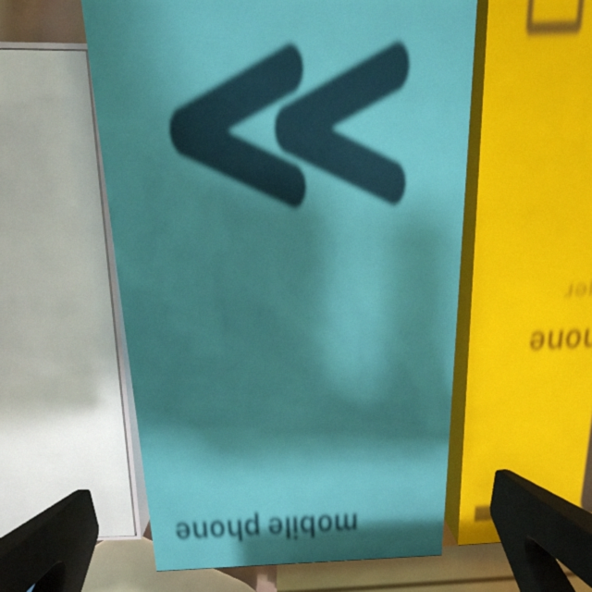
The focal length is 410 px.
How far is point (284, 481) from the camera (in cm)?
12.1
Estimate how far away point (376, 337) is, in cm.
11.2
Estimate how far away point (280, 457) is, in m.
0.119
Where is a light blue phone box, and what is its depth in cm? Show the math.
Pixel: (268, 438)
Opposite edges: (119, 285), (458, 285)
Apparent size = 458 − 119 = 339 px
Actual size ≈ 9.0 cm
Distance from the camera = focal length × actual size ÷ apparent size = 410 × 9.0 ÷ 339 = 10.9 cm
